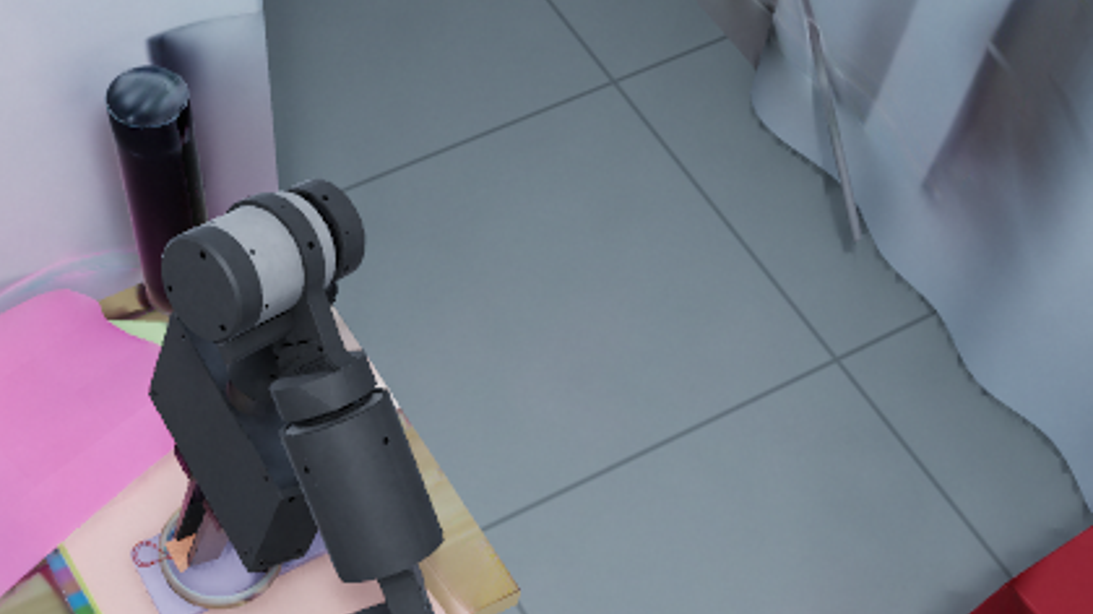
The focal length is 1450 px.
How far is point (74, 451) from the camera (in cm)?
110.7
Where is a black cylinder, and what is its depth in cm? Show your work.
Position in the image: (175, 188)
Edge pixels: (125, 197), (202, 181)
Size in pixels = sqrt((202 - 125)^2 + (197 - 181)^2) = 79 px
Physical size: about 5.8 cm
Distance from the camera = focal length * physical size / size in pixels = 1450 * 5.8 / 79 = 106.5 cm
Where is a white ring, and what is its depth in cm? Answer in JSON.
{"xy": [167, 532], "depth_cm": 106.5}
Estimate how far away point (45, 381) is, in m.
1.148
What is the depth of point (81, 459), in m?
1.104
